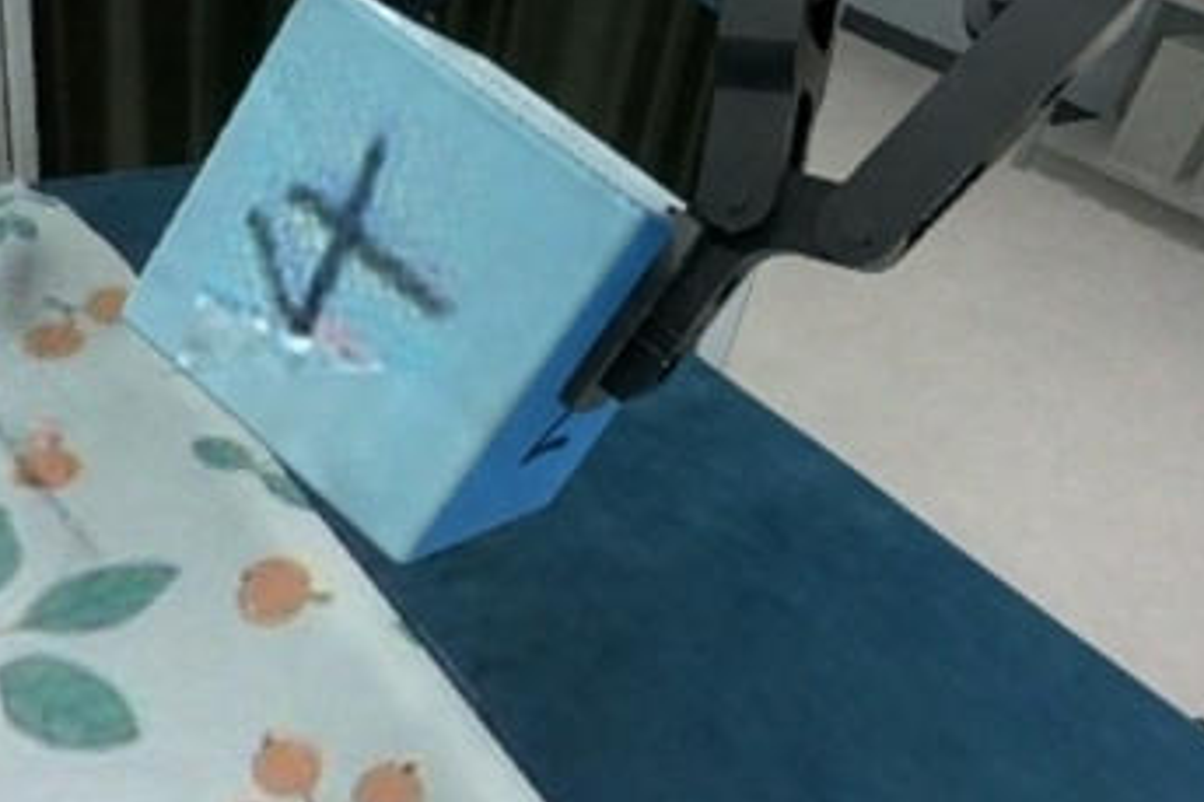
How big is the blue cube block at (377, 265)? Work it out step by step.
True size ≈ 8.9 cm
Edges: (213, 148), (604, 427)
Size in pixels = √((604 − 213)² + (427 − 148)²) = 480 px
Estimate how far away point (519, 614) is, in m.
0.375
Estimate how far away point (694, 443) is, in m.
0.471
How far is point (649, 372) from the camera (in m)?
0.190
